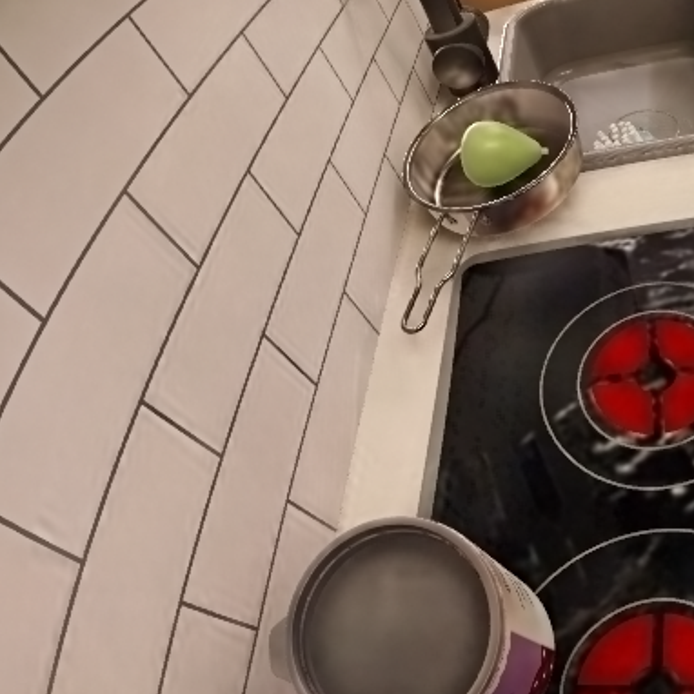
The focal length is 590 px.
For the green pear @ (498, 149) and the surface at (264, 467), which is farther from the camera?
the green pear @ (498, 149)
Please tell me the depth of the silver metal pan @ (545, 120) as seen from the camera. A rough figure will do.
12 inches
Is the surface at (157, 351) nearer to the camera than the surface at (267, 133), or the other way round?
the surface at (157, 351)
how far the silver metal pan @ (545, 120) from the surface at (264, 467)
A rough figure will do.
9 inches
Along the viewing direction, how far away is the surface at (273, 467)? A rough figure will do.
8 inches
